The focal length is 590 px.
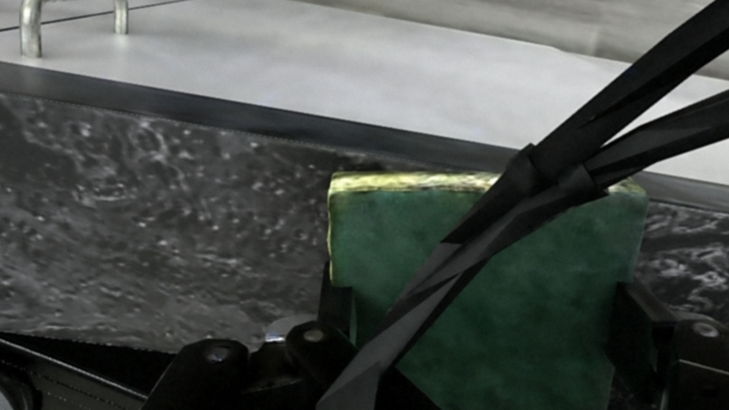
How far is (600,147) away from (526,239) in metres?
0.07

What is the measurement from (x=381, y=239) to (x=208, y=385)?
2.15 inches

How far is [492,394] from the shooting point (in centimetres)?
16.2

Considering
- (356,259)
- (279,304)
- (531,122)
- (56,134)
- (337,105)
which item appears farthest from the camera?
(531,122)

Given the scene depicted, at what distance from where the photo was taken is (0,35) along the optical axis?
298 millimetres

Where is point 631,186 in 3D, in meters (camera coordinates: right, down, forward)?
(0.067, -0.005, 0.145)

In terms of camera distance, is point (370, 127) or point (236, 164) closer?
point (236, 164)

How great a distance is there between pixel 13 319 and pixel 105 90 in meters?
0.09

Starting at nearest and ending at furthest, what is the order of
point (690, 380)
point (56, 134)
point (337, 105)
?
point (690, 380) < point (56, 134) < point (337, 105)

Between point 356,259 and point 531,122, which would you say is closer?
point 356,259

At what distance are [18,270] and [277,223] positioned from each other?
89mm

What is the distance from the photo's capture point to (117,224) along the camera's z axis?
0.19 meters

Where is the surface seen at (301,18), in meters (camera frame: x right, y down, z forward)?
(-0.068, -0.204, 0.646)

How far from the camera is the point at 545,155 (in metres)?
0.08

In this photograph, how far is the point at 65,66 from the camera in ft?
0.85

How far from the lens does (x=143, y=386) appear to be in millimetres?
335

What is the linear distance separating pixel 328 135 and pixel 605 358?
0.349 feet

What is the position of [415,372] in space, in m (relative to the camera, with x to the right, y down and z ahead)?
(0.014, 0.045, 0.159)

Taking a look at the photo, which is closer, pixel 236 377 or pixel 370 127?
pixel 236 377

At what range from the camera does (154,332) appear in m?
0.21

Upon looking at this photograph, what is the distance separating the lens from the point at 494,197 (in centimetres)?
8.5

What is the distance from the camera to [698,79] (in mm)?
826

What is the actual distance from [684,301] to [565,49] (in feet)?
2.96
